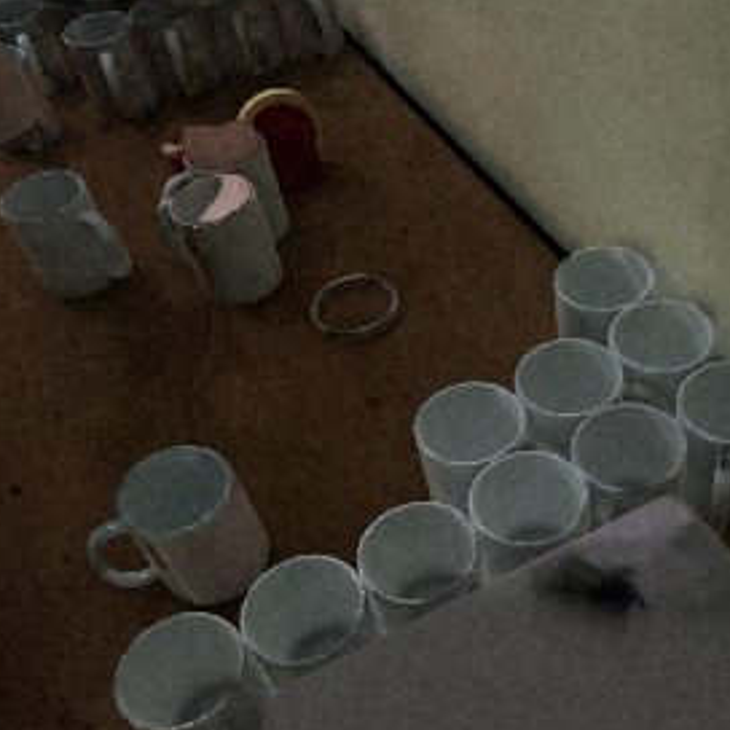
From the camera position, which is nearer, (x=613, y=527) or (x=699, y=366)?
(x=613, y=527)

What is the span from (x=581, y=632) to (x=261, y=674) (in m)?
0.23

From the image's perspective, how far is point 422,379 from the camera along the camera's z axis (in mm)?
868

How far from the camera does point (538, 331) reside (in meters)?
0.88

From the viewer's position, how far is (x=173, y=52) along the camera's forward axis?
1.24 metres

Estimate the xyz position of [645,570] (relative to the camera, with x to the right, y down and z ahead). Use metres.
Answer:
(0.159, 0.116, 0.506)

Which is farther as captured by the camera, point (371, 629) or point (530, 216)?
point (530, 216)

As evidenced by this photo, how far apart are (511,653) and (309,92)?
93.6 cm

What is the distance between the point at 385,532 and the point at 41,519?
340mm

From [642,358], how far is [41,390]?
1.856 feet

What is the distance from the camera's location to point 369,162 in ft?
3.72

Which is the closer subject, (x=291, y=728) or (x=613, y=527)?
(x=291, y=728)

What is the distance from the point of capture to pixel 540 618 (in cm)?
49.6

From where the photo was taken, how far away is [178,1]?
4.128 feet

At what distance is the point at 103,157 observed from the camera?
1.24 m

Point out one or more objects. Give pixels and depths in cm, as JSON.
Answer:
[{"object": "white mug", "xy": [55, 229], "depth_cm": 99.3}]

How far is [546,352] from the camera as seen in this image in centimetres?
73.3

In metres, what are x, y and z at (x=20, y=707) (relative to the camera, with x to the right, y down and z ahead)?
(-0.248, 0.252, 0.711)
